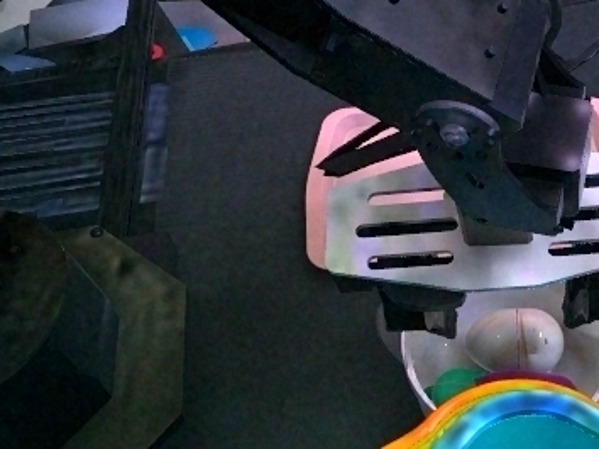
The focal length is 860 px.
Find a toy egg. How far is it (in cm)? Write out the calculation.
Position in the image: (508, 338)
Opposite edges: (465, 339), (563, 339)
Size in the image = 563 - 465 = 98 px
Real size ≈ 5.6 cm
Depth = focal length * real size / size in the image = 860 * 5.6 / 98 = 49.1 cm
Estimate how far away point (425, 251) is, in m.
0.36
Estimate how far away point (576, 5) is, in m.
0.73
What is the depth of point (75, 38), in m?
1.10
